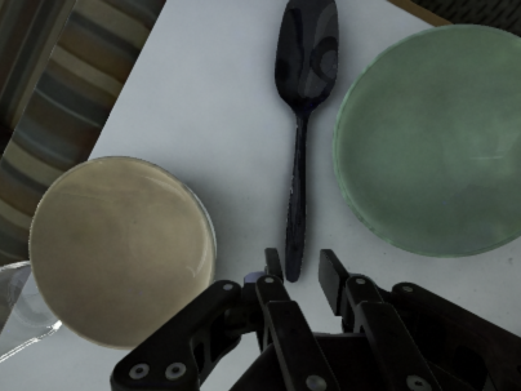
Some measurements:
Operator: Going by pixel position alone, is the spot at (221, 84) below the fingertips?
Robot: no
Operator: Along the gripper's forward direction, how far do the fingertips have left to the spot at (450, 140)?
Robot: 8.7 centimetres
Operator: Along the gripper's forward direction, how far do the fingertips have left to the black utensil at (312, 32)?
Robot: 10.5 centimetres
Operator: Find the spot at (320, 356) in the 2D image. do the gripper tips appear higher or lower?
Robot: higher
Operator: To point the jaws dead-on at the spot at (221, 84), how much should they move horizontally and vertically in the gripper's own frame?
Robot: 5.8 centimetres left and 12.4 centimetres up
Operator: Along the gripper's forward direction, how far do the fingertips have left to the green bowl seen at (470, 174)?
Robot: 7.0 centimetres
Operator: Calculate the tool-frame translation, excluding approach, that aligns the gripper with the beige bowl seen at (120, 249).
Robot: 16.2 centimetres left and 3.6 centimetres down
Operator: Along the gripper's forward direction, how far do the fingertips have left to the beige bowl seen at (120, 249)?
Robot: 10.1 centimetres
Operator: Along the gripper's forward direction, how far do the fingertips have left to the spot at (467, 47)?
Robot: 4.8 centimetres
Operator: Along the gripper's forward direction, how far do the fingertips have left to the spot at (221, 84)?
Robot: 12.8 centimetres
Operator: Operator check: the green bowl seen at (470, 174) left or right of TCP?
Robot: right
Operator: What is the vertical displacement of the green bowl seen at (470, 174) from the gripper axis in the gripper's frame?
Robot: 4.4 centimetres up
